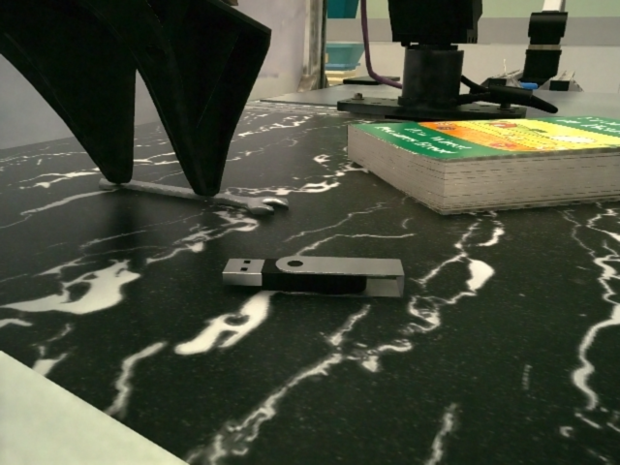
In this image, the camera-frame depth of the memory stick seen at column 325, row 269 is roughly 165 millimeters.
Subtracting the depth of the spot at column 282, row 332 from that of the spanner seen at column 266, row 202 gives 107 millimeters.
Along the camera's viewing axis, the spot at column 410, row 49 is 550 millimeters out.
